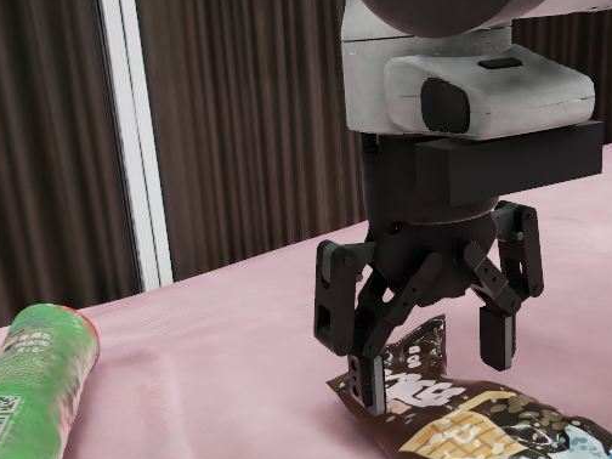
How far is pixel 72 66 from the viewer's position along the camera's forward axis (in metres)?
0.667

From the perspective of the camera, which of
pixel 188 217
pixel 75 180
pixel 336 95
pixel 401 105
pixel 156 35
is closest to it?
pixel 401 105

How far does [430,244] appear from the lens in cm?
37.4

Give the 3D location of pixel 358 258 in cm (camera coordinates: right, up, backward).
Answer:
(2.9, -1.5, -36.3)

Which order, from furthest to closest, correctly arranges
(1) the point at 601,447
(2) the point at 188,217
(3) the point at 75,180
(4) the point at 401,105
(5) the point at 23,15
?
(2) the point at 188,217 → (3) the point at 75,180 → (5) the point at 23,15 → (1) the point at 601,447 → (4) the point at 401,105

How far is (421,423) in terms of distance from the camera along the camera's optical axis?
39.5cm

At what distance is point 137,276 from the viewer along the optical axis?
76.3 centimetres

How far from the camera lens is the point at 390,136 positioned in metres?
0.343

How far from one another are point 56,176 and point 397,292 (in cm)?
43.6

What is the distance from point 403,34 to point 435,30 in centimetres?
9.3

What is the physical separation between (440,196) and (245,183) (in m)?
0.594

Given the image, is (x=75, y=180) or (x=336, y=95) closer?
(x=75, y=180)

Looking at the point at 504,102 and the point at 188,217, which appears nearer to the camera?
the point at 504,102

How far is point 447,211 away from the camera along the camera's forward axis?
34.4 centimetres

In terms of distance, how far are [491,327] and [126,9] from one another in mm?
505

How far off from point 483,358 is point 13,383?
29.5 cm

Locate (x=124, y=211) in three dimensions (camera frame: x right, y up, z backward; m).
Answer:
(-0.200, 0.019, -0.738)

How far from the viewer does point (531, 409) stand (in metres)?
0.377

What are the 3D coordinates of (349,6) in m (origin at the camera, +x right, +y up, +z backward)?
(0.022, 0.114, -0.343)

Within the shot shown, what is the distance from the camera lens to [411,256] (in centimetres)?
37.0

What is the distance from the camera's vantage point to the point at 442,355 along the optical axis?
0.457 m

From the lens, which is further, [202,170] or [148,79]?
[202,170]

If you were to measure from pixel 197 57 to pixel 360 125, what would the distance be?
488 mm
